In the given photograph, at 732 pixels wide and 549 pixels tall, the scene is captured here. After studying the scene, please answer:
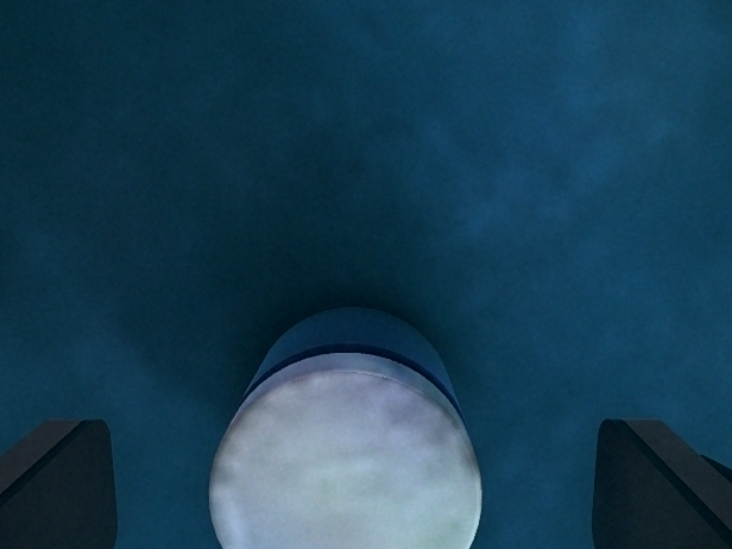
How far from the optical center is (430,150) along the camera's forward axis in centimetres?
11.4

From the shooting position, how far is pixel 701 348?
4.74 inches

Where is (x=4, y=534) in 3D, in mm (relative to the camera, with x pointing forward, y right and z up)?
(63, -37, -26)

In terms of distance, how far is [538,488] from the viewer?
12.6cm

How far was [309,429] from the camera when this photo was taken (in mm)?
85

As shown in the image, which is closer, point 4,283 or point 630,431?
point 630,431

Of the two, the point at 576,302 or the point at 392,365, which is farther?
the point at 576,302

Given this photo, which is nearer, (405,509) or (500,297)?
(405,509)

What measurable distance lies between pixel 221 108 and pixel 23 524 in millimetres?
74

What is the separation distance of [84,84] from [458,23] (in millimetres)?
68

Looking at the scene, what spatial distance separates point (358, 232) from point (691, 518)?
72 mm

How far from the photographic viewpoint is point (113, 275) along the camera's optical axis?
119mm

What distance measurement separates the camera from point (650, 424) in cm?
8.1

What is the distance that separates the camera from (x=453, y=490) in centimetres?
8.6

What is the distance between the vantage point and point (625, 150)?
113mm

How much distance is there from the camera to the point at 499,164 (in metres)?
0.11

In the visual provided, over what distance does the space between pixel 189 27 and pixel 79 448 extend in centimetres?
7.3

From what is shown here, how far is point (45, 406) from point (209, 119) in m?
0.07

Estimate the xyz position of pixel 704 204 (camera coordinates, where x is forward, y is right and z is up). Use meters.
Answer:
(0.115, 0.064, 0.013)

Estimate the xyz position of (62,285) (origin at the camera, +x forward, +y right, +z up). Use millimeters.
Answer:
(119, -58, -2)

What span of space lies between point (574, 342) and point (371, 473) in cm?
5.5
